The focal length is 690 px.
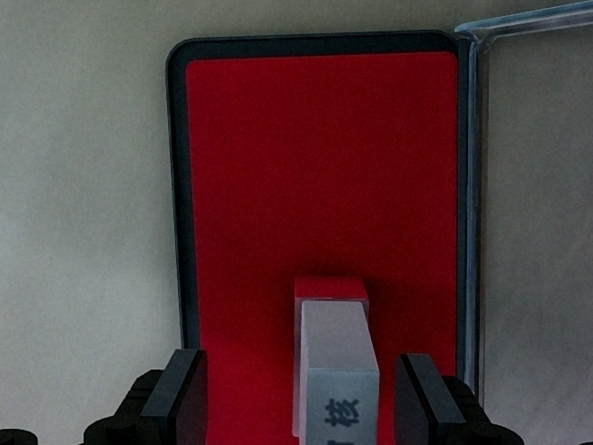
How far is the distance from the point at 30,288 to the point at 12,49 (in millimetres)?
68

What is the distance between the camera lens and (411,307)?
7.57 inches

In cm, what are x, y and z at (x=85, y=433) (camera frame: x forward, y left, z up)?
(11.3, 3.5, -3.5)

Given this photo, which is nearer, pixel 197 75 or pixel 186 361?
pixel 186 361

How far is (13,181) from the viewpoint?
0.20 metres

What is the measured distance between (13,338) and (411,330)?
0.12 m

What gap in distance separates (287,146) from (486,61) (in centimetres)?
5.9

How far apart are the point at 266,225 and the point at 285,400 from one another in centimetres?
5.1

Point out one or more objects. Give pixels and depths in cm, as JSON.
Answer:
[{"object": "rectangular stamp", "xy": [320, 408], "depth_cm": 13.0}]

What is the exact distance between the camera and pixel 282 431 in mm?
199

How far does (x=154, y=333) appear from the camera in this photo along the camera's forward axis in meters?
0.20

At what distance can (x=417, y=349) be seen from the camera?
19.4 centimetres

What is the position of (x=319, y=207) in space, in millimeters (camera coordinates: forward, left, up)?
(187, -6, 4)

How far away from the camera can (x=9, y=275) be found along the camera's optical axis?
199 millimetres

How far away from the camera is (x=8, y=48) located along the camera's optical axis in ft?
0.62

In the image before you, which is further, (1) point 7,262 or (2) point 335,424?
(1) point 7,262

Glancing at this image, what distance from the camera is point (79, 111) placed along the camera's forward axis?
0.628 ft
